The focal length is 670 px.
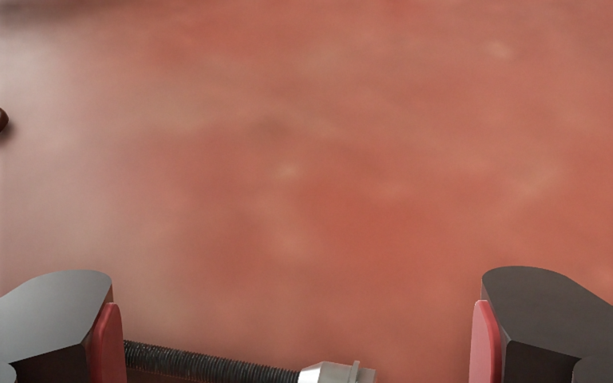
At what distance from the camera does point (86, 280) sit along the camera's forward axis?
0.615 ft

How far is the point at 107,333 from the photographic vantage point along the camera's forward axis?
0.545 feet

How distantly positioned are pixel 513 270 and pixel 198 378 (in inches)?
3.87

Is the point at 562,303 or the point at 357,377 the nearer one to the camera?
the point at 562,303

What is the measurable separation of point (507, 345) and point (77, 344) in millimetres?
98

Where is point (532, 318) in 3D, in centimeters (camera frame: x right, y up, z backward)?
(5.5, -3.1, -16.3)

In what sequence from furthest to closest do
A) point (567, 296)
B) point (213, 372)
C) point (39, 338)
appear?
point (213, 372)
point (567, 296)
point (39, 338)

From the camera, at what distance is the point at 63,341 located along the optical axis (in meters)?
0.153

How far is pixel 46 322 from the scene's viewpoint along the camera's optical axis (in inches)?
6.40

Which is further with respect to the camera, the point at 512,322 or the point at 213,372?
the point at 213,372

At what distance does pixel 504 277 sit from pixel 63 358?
0.117 m

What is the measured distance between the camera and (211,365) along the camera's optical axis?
7.85 inches

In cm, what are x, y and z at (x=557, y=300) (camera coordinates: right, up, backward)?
(6.5, -2.8, -17.3)

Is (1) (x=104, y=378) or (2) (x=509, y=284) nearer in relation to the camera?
(1) (x=104, y=378)

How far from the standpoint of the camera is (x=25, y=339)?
6.08 inches

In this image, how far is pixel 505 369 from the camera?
155mm

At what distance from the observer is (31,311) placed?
0.169 meters

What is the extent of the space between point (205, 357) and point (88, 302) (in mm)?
44

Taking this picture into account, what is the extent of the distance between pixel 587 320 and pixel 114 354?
0.391 feet

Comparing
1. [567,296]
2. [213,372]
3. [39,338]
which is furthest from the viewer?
[213,372]

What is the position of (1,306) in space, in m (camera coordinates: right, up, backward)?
(-0.078, -0.029, -0.172)

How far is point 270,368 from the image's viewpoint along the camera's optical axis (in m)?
0.198
